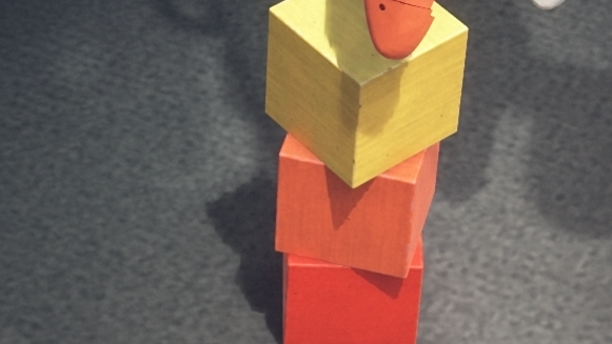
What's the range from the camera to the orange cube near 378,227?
The distance from the camera to the orange cube near 378,227 is 554 mm.
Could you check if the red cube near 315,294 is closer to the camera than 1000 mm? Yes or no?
Yes
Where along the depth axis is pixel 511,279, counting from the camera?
The depth of pixel 511,279 is 606 mm.
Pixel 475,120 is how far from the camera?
From the viewpoint of this photo, pixel 475,120 is 644 mm away.
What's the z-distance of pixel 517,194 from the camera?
From where the picture was taken, pixel 517,194 is about 626 mm away.
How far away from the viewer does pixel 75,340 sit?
The camera is separated from pixel 75,340 by 587 mm.
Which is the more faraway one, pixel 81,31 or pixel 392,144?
Looking at pixel 81,31 and pixel 392,144, the one further back is pixel 81,31.
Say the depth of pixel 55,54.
By my estimate, pixel 55,54 is 656 mm from the camera.
